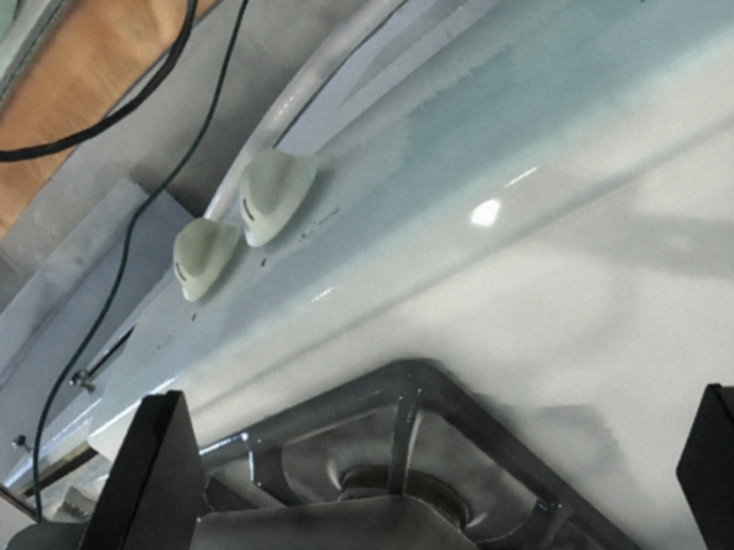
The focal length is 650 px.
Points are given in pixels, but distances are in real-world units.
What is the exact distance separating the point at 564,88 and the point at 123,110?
0.176m

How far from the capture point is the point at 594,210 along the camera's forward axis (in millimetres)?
194

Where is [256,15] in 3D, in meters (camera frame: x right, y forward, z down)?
(-0.216, 1.190, -0.506)

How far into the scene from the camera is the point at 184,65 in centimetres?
132.2

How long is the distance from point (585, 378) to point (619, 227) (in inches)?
2.99

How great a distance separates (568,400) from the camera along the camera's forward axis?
10.15 inches

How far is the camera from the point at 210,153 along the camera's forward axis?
4.804 ft

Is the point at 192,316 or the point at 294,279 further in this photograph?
the point at 192,316

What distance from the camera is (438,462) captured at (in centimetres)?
36.5

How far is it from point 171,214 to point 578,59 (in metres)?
1.451

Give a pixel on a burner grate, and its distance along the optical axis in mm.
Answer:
(348,404), 289 mm

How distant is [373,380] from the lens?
27.7cm

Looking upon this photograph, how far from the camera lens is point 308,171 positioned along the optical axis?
0.308 metres

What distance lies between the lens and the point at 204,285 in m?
0.353

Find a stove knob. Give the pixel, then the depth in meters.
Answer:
(198, 264), 0.360 meters

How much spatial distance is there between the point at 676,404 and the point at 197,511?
20.7cm

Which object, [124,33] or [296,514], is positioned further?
[296,514]

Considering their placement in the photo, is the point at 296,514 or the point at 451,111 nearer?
the point at 451,111

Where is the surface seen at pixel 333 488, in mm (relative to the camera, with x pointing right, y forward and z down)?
(-24, 437, 148)
